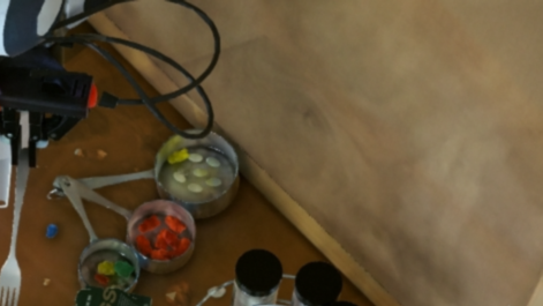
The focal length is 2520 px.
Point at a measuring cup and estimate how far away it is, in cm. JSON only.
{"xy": [213, 144], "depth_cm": 266.6}
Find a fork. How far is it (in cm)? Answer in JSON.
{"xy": [9, 269], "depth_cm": 244.7}
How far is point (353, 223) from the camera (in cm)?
253.6
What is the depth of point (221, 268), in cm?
262.1
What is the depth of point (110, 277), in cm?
260.7
